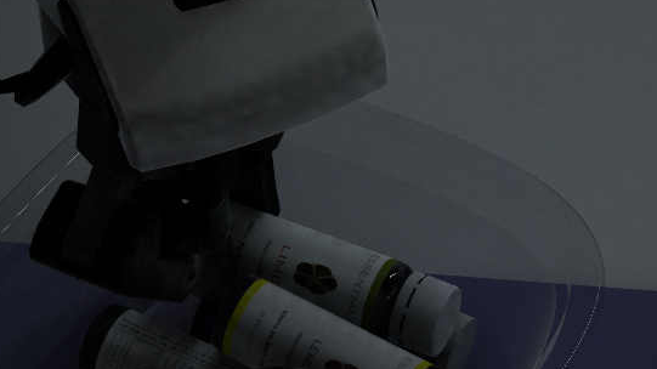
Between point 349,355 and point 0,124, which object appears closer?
point 349,355

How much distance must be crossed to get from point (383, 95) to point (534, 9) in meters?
0.07

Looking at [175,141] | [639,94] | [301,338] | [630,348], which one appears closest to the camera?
[175,141]

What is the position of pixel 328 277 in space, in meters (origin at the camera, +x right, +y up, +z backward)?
(0.000, -0.026, -0.952)

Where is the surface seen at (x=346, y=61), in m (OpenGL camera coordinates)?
(0.004, 0.028, -0.765)

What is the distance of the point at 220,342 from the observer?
94.7 centimetres

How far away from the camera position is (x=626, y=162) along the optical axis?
1.06 metres

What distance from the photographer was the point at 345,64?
76.6 centimetres

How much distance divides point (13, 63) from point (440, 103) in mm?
135

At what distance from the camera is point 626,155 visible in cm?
105.8

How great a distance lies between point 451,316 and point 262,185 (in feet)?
0.21

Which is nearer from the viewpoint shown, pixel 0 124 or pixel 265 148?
pixel 265 148

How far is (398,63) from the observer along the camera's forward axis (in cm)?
108.3

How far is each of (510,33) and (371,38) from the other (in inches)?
13.07

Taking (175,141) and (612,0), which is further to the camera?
(612,0)

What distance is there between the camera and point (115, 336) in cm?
96.0

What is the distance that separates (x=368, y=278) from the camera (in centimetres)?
95.0

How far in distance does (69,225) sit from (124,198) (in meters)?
0.02

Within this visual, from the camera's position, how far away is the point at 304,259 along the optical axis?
37.61 inches

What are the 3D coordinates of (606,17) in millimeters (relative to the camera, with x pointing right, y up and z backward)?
(90, 54, -1102)

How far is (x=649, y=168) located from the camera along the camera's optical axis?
1.05 m

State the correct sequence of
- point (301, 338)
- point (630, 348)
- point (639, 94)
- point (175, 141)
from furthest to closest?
point (639, 94)
point (630, 348)
point (301, 338)
point (175, 141)

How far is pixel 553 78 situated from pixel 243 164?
0.16 metres
